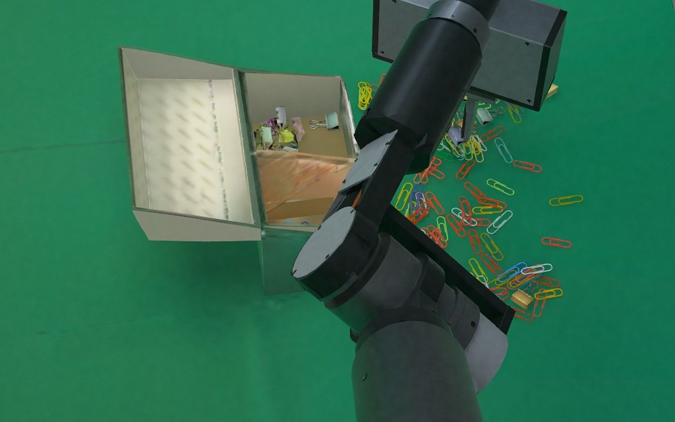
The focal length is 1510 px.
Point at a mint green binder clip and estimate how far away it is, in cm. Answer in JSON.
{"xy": [332, 122], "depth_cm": 140.3}
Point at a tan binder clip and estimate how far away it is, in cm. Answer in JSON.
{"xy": [525, 302], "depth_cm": 132.9}
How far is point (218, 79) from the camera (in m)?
1.355
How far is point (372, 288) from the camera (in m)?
0.896
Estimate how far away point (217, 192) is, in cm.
128.2
